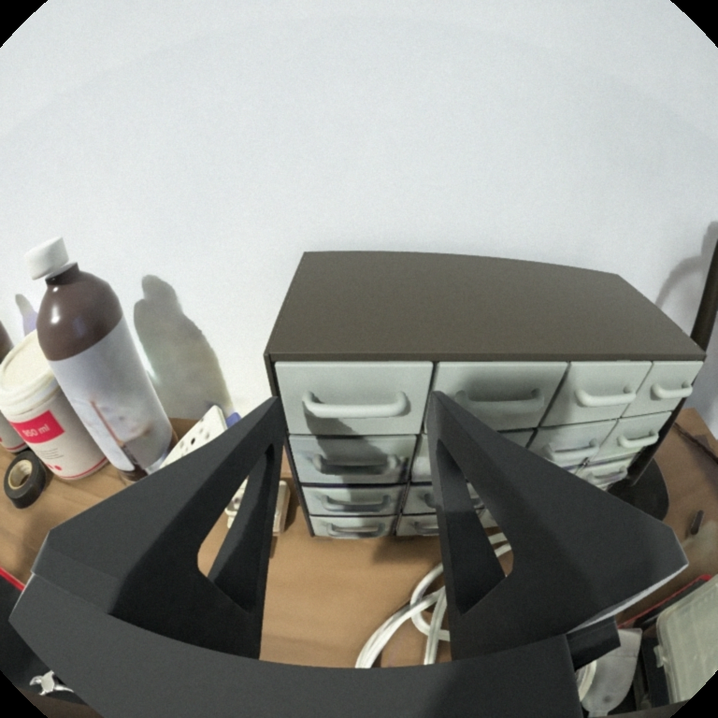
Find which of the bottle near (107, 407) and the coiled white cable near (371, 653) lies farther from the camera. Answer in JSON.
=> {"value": "bottle"}
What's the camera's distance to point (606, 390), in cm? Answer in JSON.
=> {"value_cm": 11.5}
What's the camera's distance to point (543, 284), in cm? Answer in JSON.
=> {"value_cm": 15.2}
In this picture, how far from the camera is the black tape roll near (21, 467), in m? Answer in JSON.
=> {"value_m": 0.192}
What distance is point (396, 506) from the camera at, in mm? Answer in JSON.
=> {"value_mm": 168}
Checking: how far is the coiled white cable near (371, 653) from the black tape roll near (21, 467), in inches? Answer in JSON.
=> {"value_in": 14.2}
